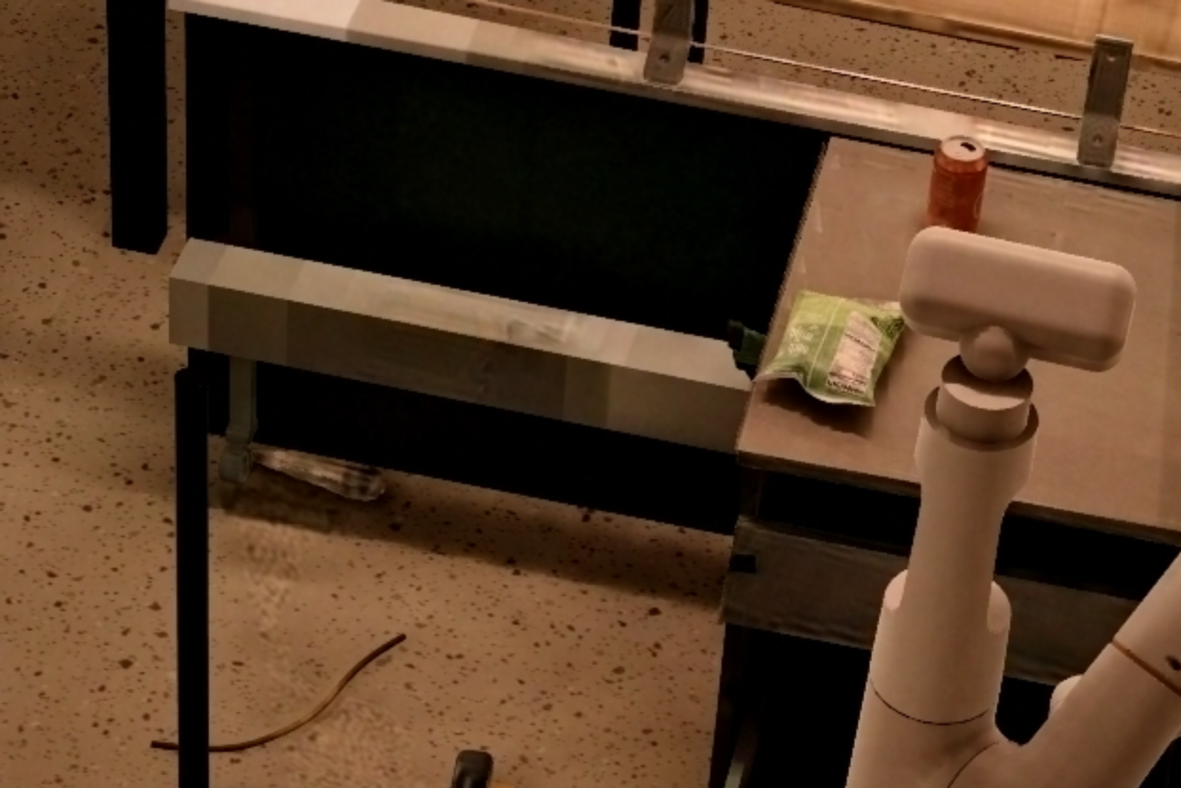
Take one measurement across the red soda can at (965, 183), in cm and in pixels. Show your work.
Actual span ≈ 6.7 cm
Opposite edges: (930, 179), (985, 186)
Span in the image = √((985 − 930)² + (186 − 179)²) = 55 px
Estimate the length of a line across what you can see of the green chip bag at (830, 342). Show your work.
Actual span ≈ 12.3 cm
Opposite edges: (786, 330), (888, 359)
Span in the image = √((888 − 786)² + (359 − 330)²) = 106 px
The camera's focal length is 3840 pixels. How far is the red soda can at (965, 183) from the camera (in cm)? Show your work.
Depth = focal length × actual span / span in the image = 3840 × 6.7 / 55 = 467.8 cm
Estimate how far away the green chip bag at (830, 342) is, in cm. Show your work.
Depth = focal length × actual span / span in the image = 3840 × 12.3 / 106 = 445.6 cm
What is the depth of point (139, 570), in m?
5.39
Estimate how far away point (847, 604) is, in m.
4.46
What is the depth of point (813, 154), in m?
5.06
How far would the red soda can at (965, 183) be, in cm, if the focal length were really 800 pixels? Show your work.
Depth = focal length × actual span / span in the image = 800 × 6.7 / 55 = 97.5 cm
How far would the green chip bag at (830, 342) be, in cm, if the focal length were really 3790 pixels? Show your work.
Depth = focal length × actual span / span in the image = 3790 × 12.3 / 106 = 439.8 cm
